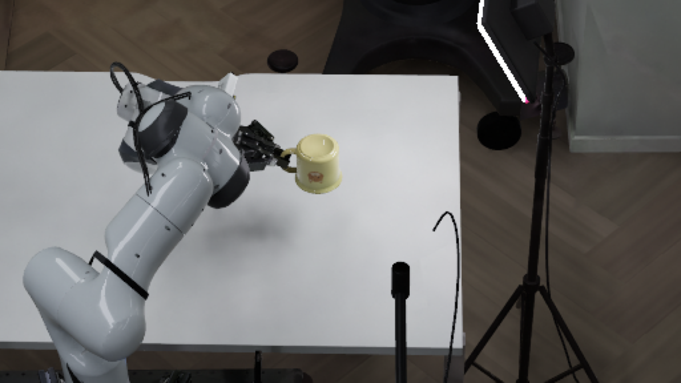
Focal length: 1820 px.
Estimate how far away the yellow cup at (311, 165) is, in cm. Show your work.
Actual size: about 11.7 cm
Edges: (307, 135), (315, 193)
Size in the image = sqrt((315 - 307)^2 + (193 - 135)^2) = 59 px
Distance from the camera = focal length * actual size / size in the image = 1820 * 11.7 / 59 = 360.9 cm
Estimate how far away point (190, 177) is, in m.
3.038
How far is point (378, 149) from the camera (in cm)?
390.3
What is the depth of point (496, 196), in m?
4.822
